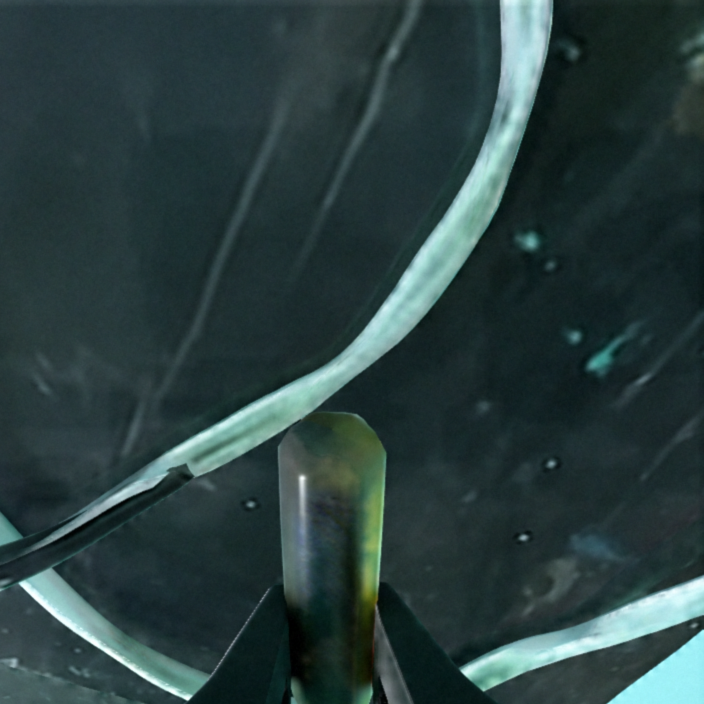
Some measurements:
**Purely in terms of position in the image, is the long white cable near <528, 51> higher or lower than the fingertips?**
higher

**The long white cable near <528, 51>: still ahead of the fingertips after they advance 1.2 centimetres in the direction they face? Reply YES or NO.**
YES

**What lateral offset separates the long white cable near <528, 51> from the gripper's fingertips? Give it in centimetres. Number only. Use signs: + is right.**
+3.1

